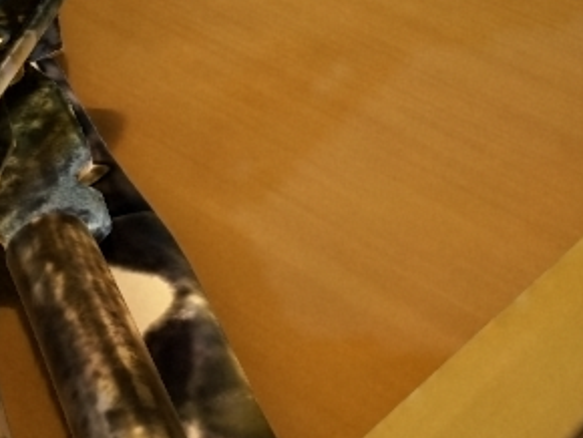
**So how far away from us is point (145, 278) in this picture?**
0.237 m

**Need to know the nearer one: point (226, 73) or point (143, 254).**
point (143, 254)

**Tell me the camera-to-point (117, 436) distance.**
0.197 m

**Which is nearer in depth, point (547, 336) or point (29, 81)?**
point (547, 336)

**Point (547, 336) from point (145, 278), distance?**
0.110 m

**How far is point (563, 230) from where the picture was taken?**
0.269 m

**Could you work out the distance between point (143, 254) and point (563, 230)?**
0.092 m

